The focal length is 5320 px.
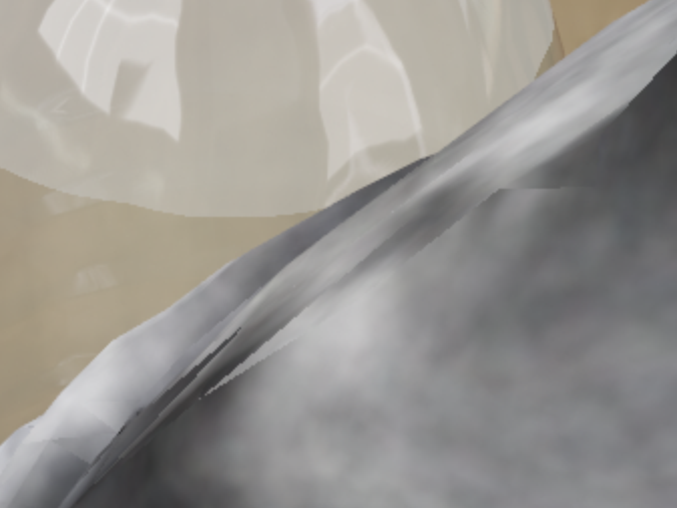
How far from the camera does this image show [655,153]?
11.52 inches

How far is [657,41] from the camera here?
1.004 feet

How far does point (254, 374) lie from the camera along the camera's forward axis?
310mm

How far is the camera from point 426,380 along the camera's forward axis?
301 millimetres

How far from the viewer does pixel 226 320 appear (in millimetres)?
332

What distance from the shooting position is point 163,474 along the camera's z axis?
12.38 inches

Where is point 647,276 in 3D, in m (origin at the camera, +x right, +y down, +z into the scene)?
(0.017, 0.001, 0.294)

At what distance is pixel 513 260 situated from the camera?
29.9cm

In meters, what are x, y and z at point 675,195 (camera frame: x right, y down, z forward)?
(0.019, -0.003, 0.292)

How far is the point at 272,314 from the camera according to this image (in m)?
0.316

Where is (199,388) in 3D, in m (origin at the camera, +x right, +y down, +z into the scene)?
(-0.008, 0.008, 0.316)

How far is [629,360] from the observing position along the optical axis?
295mm
